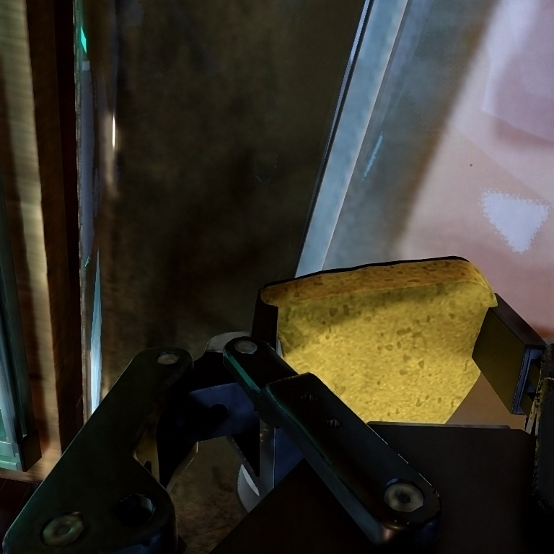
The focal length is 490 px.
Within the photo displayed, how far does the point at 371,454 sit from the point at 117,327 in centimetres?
16.8

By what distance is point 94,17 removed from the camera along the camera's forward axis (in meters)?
0.152

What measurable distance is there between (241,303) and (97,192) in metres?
0.072

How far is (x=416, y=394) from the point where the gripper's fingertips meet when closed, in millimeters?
34

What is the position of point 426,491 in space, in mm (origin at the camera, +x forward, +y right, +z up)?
(73, 22, -32)

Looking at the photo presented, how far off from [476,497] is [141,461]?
0.193 feet

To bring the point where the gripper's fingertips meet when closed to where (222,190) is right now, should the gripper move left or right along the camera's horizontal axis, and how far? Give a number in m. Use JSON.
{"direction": "left", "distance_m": 0.052}

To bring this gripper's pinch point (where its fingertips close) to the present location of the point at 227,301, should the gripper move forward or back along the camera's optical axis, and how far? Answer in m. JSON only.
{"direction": "forward", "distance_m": 0.038}

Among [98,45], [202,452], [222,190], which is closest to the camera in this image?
[98,45]

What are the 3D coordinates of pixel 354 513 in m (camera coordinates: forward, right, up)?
(0.074, 0.012, -0.036)

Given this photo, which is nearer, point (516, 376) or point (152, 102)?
point (516, 376)

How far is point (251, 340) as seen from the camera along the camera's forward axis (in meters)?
0.125

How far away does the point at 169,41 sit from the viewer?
15.3 cm

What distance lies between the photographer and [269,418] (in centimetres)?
9.9

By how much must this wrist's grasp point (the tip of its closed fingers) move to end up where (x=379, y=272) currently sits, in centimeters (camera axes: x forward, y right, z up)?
(-2.1, -0.1, 1.3)

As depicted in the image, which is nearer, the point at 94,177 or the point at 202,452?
the point at 94,177

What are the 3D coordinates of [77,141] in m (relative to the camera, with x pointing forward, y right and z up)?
(0.183, -0.074, 0.050)

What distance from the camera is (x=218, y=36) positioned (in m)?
0.152

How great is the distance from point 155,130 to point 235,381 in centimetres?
9.7

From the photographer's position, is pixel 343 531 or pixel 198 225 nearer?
pixel 343 531

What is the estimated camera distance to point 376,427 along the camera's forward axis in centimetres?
9.8

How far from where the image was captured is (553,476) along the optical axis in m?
0.078

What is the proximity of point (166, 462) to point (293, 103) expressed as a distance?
115mm

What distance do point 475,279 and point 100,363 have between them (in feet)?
0.575

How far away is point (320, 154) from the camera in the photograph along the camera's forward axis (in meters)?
0.171

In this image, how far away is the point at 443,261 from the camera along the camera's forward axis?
0.506 feet

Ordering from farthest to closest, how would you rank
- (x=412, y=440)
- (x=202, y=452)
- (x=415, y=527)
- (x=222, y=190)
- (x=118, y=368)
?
(x=202, y=452) → (x=118, y=368) → (x=222, y=190) → (x=412, y=440) → (x=415, y=527)
